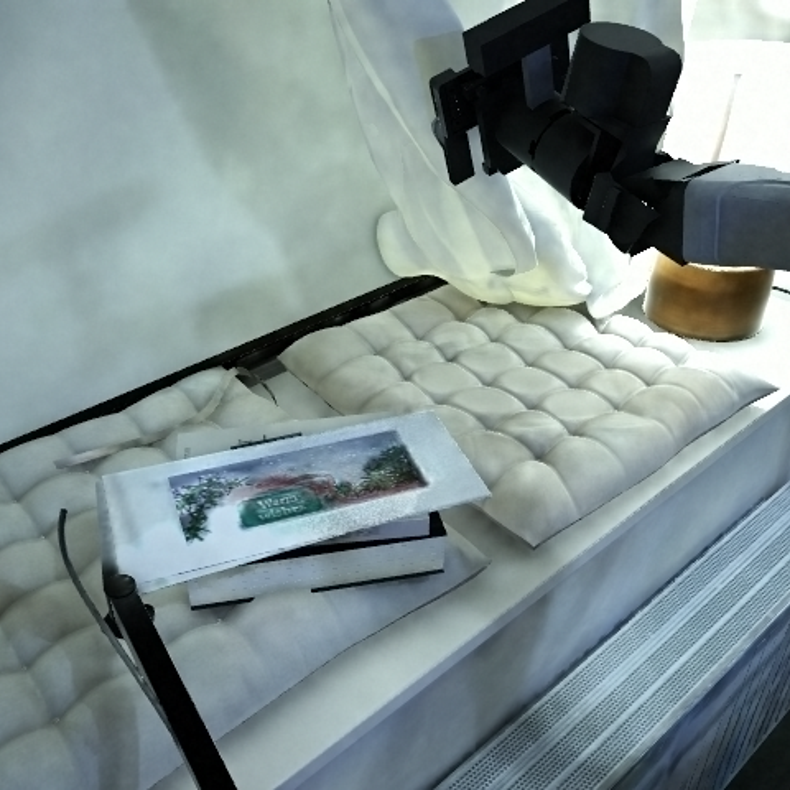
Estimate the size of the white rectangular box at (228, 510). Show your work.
Actual size ≈ 31.0 cm
Endpoints: (100, 539), (465, 457)
Size in pixels = √((465 - 100)² + (539 - 457)²) = 374 px
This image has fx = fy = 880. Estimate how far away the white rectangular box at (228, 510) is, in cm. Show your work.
Distance from the camera = focal length · actual size / size in pixels = 880 · 31.0 / 374 = 72.9 cm
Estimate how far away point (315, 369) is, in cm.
104.4
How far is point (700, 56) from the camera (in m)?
1.154
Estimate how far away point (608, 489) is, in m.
0.891
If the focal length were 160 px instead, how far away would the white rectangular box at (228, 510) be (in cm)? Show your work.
Distance from the camera = focal length · actual size / size in pixels = 160 · 31.0 / 374 = 13.3 cm
